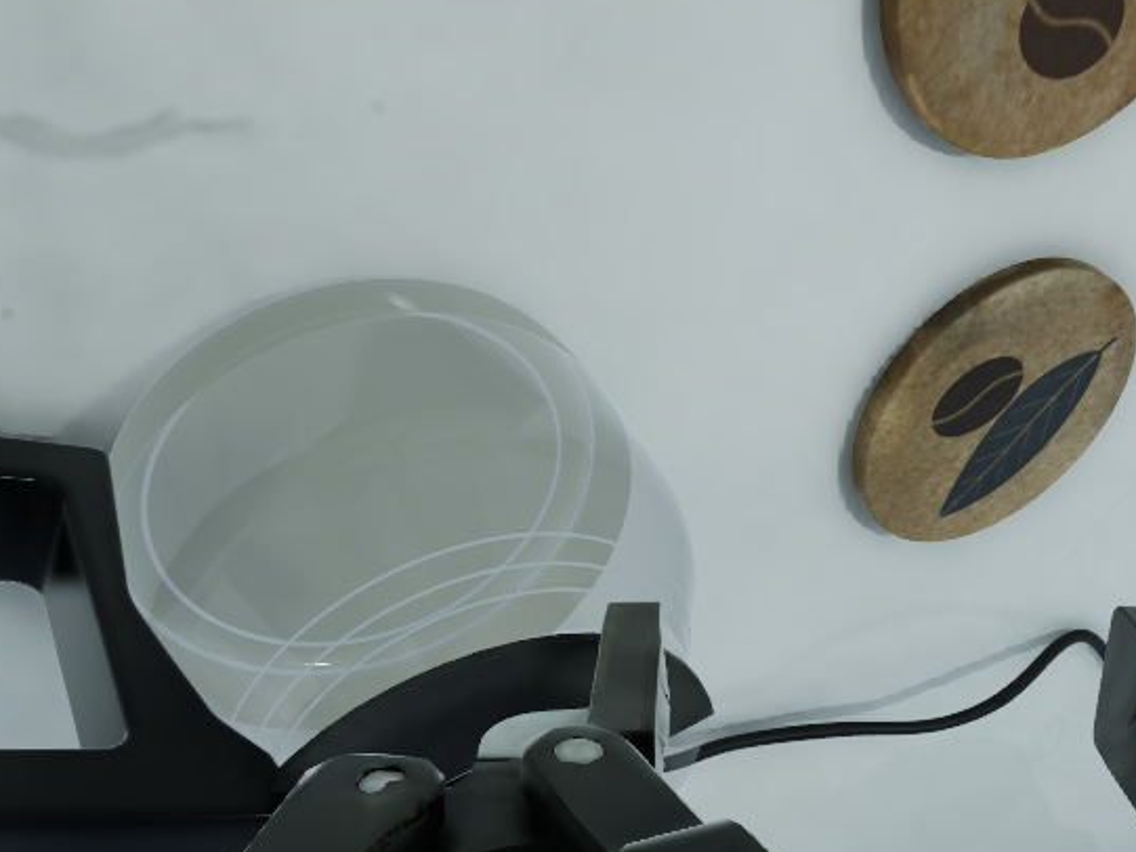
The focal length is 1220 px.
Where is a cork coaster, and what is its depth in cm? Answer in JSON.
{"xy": [996, 395], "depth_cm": 36.0}
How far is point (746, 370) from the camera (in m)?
0.319
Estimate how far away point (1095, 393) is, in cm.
38.2
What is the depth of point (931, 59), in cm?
26.9
